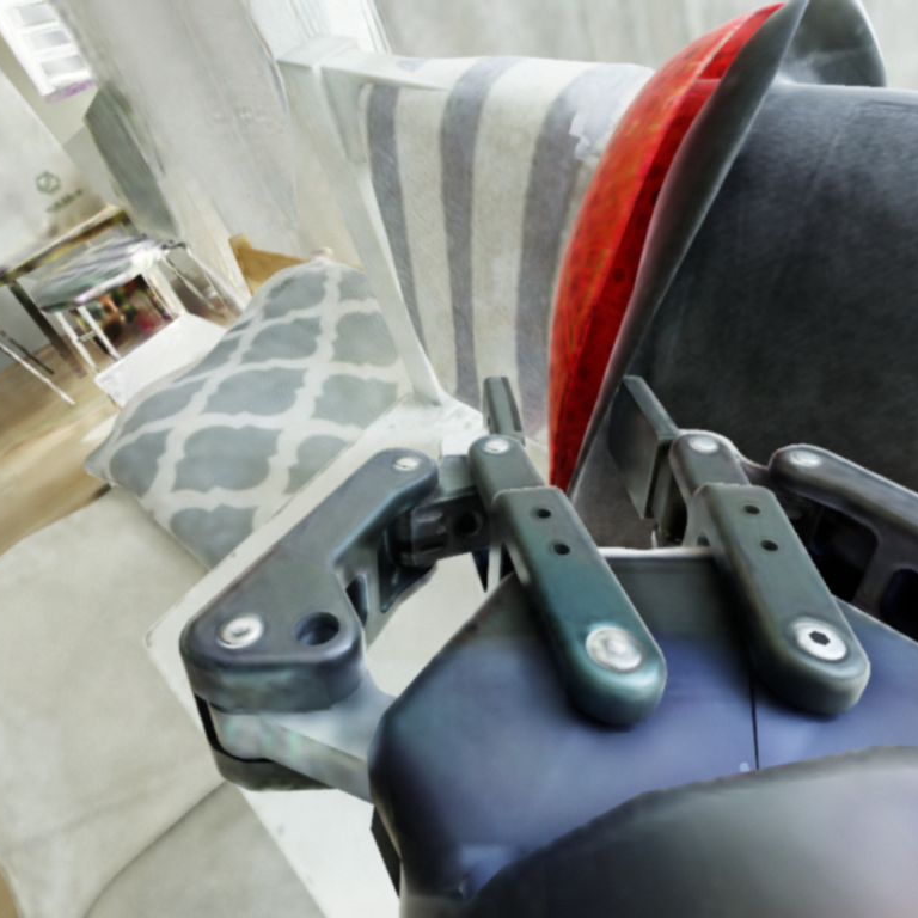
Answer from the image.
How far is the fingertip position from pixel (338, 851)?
~263 millimeters.
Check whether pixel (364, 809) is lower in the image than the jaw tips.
Yes.
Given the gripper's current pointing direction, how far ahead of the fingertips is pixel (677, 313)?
~15 millimeters.
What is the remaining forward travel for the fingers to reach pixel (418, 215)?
~144 millimeters.
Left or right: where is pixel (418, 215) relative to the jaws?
Left.
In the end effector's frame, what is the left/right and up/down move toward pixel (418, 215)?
Left 41 millimeters, then up 29 millimeters.
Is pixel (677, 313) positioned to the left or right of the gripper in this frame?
Right.
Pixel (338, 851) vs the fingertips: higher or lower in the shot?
Lower.
